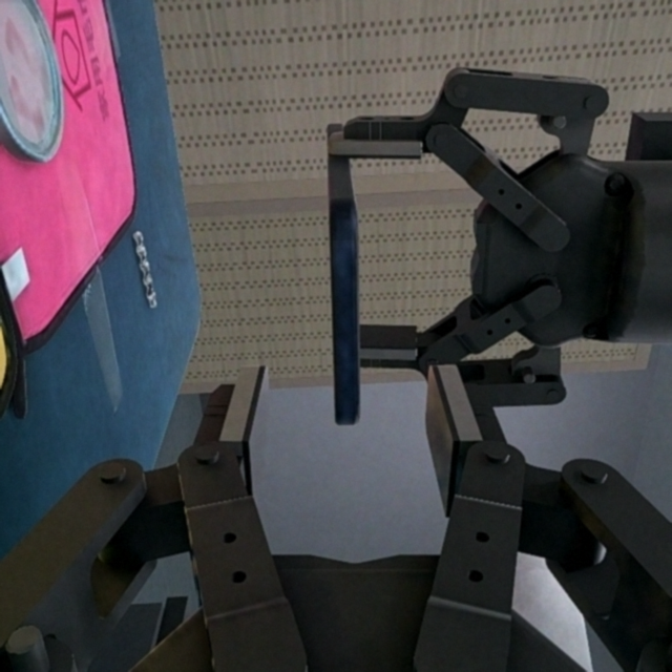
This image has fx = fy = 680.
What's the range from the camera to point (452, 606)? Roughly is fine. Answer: 0.1m
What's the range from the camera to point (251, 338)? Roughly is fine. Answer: 1.6m
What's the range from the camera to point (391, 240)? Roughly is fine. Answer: 1.5m
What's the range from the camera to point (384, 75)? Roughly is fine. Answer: 1.3m
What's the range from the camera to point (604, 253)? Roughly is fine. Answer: 0.3m
